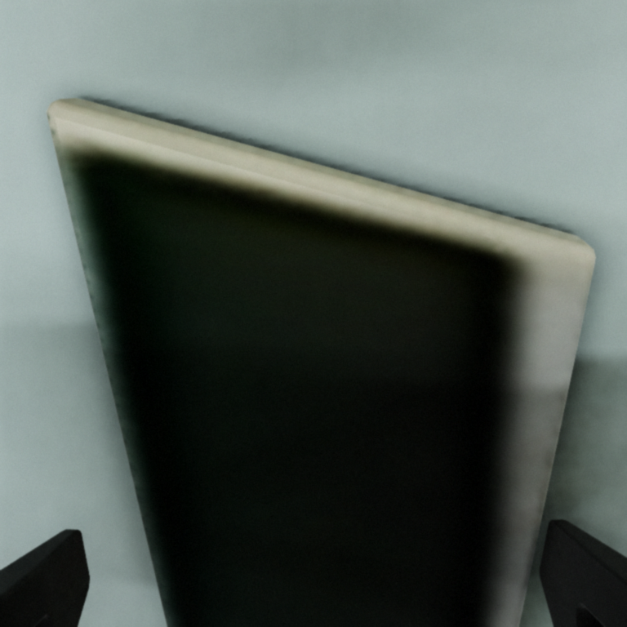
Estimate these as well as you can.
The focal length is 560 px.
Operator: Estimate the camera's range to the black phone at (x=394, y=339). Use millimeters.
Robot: 90 mm
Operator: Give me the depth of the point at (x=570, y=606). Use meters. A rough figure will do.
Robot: 0.10 m
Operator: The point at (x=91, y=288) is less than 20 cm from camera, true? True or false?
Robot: true
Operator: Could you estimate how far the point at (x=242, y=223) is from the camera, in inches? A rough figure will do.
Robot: 3 in
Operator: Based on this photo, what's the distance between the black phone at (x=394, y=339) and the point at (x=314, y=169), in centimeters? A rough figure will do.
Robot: 3 cm
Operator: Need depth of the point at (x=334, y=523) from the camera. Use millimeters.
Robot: 107 mm
